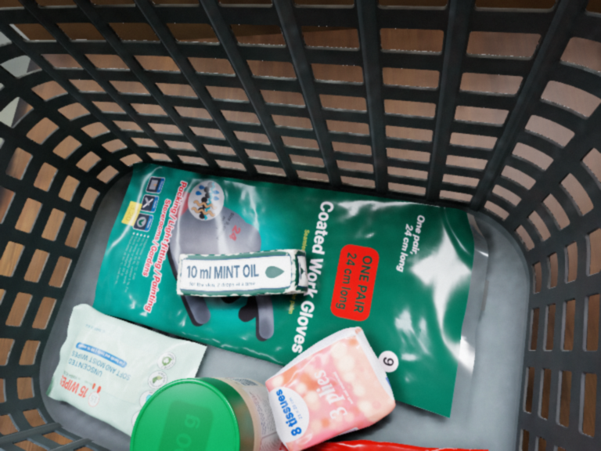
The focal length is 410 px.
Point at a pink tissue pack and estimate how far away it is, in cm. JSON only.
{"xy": [336, 365], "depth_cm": 26.4}
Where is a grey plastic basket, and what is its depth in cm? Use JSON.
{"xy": [498, 405], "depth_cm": 26.4}
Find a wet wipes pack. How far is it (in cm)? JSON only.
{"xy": [136, 362], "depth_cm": 31.0}
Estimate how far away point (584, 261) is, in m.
0.200
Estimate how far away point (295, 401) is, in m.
0.264
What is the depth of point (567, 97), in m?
0.341
